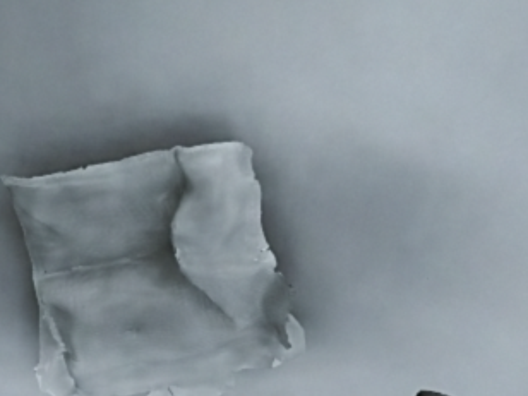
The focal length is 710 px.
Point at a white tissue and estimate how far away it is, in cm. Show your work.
Location: (127, 276)
Opposite edges: (37, 302), (275, 260)
Size in pixels = √((275 - 37)² + (302 - 260)²) = 242 px
Physical size ≈ 5.2 cm
Depth = focal length · physical size / size in pixels = 710 · 5.2 / 242 = 15.3 cm
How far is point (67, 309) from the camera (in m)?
0.15
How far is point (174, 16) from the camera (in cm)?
12.3
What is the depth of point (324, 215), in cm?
14.6
